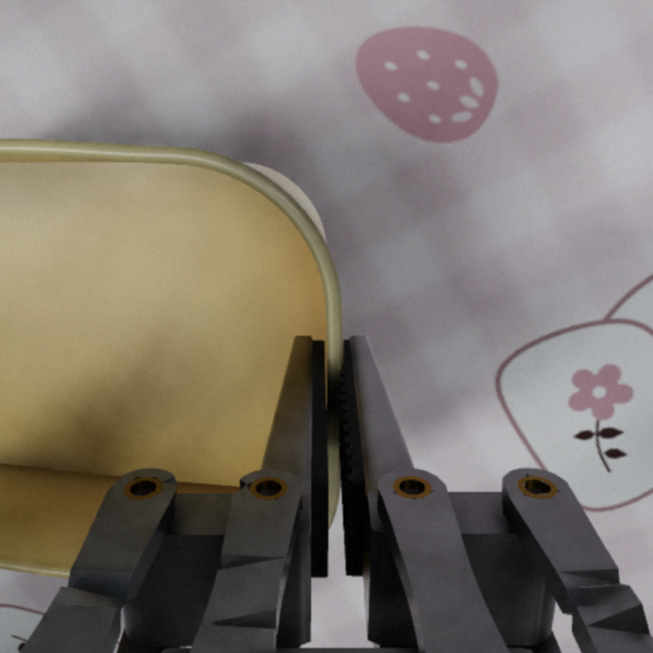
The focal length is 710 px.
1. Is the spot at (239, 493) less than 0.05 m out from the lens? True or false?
False
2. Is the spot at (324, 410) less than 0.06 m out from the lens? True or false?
False
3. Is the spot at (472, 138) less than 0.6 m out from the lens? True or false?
True
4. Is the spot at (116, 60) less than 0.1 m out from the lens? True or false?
False
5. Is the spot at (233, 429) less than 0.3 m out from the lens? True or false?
True
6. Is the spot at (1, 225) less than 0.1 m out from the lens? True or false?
False
